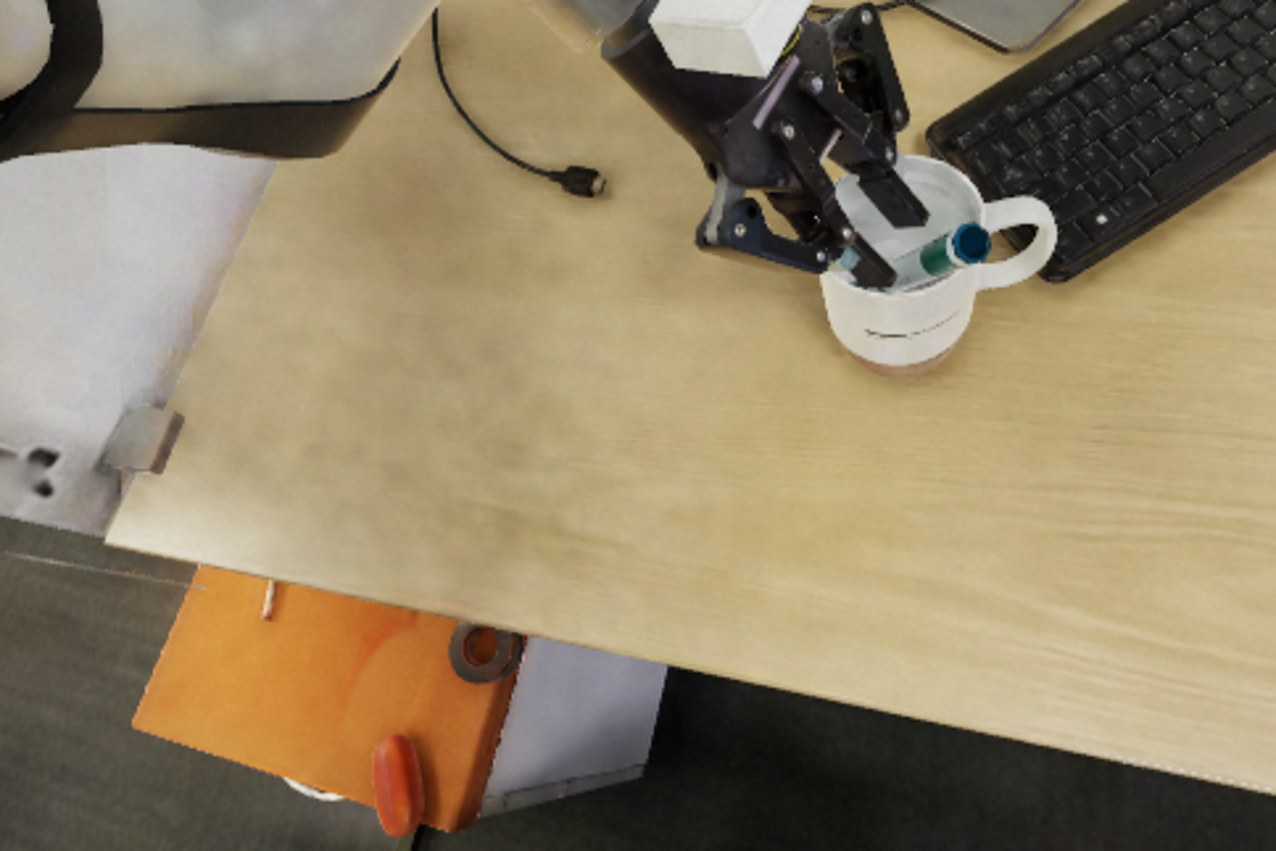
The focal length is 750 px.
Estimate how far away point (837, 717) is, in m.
1.131
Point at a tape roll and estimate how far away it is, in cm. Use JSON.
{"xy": [473, 670], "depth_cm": 68.8}
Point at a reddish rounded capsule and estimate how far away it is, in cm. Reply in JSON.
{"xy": [394, 773], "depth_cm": 66.8}
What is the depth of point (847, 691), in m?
0.421
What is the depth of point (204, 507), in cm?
57.3
